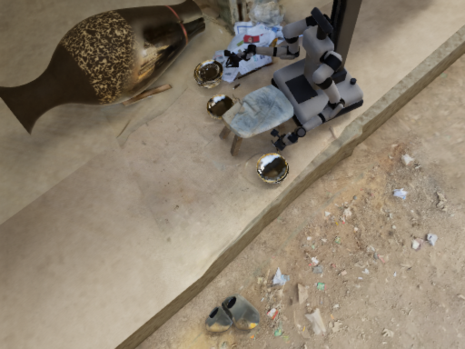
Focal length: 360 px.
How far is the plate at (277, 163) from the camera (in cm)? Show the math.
Actual size ≈ 20.7 cm
Opposite edges: (261, 178), (282, 156)
Size in the image = √((282 - 261)² + (178 - 156)²) = 30 px
Distance from the camera = focal length · actual size / size in the image = 360 · 20.7 / 30 = 248.4 cm
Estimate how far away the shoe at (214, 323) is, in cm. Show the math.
Actual size ≈ 16.8 cm
Opposite edges: (207, 329), (227, 314)
Size in the image = √((227 - 207)² + (329 - 314)²) = 25 px
Distance from the camera = focal length · actual size / size in the image = 360 · 16.8 / 25 = 241.9 cm
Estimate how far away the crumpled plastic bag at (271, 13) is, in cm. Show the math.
Actual size ≈ 26.6 cm
Opposite edges: (252, 11), (285, 16)
Size in the image = √((285 - 252)² + (16 - 11)²) = 33 px
Distance from the camera = focal length · actual size / size in the image = 360 · 26.6 / 33 = 290.2 cm
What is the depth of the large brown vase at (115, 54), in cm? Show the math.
Actual size ≈ 153.8 cm
Opposite edges: (9, 108), (201, 11)
Size in the image = √((201 - 9)² + (108 - 11)²) = 215 px
Distance from the camera = focal length · actual size / size in the image = 360 · 153.8 / 215 = 257.5 cm
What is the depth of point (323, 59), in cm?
205.8
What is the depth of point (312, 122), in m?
2.25
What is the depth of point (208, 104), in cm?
265.5
